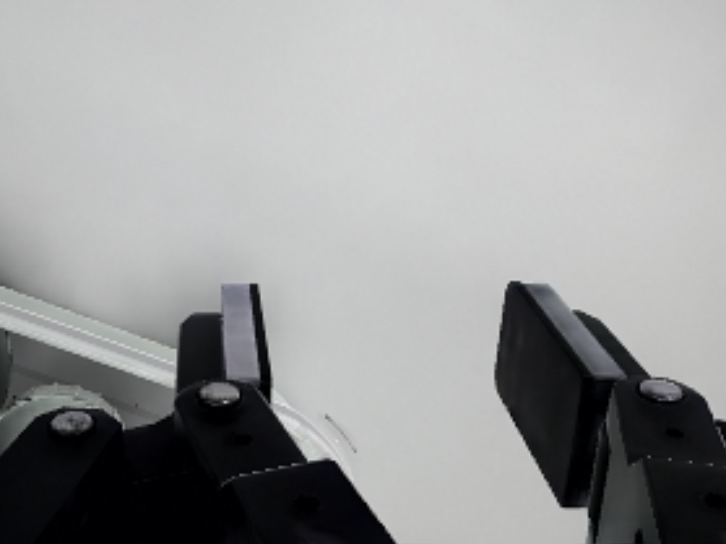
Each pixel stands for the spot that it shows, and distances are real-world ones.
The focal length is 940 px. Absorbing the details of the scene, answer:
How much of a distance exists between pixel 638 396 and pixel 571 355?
0.015 metres

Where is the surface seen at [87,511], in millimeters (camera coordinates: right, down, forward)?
(-31, 27, 103)

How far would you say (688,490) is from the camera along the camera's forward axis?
100 millimetres

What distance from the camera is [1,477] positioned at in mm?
100

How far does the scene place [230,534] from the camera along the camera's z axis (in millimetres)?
102

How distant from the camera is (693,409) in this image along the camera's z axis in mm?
125

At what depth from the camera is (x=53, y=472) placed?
0.334 feet

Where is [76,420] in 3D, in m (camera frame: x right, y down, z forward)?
(-0.035, 0.018, 0.110)

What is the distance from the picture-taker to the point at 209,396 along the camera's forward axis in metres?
0.117

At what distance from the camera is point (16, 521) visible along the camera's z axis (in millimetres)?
93

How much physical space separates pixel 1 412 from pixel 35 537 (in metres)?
0.143

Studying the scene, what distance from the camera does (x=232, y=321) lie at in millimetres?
145

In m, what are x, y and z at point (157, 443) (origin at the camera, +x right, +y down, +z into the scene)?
(-0.027, 0.022, 0.118)

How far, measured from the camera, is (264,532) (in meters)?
0.088
